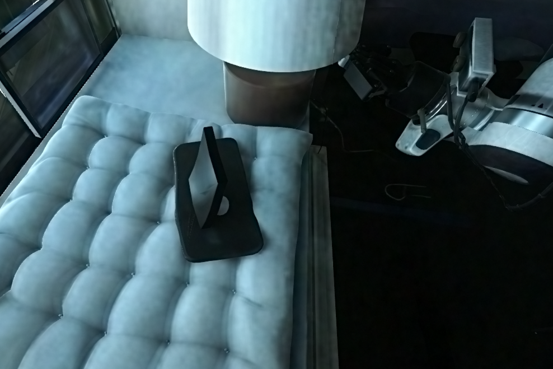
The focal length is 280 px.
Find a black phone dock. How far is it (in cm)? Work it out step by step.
Pixel: (206, 184)
Edge pixels: (199, 141), (225, 259)
Size in pixels = sqrt((225 - 199)^2 + (259 - 141)^2) = 121 px
Physical size ≈ 14.8 cm
Depth = focal length * physical size / size in pixels = 280 * 14.8 / 121 = 34.2 cm
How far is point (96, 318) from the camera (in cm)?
30.5
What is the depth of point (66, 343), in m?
0.278
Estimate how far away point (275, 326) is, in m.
0.296
